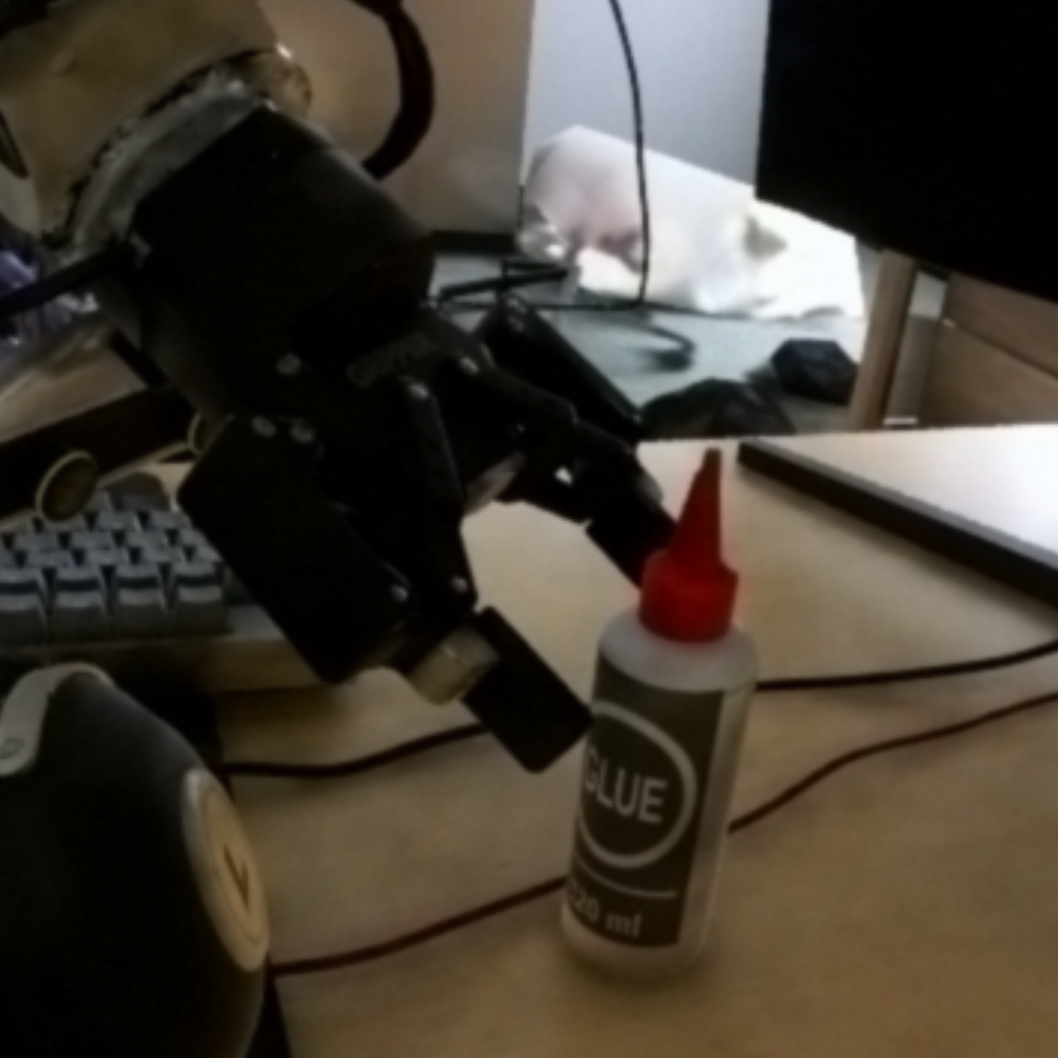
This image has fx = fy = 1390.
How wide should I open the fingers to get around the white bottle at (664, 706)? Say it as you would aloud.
forty-one millimetres

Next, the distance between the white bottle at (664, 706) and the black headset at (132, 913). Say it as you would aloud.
one hundred thirty-four millimetres

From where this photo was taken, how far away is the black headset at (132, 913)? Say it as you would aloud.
two hundred sixty-eight millimetres

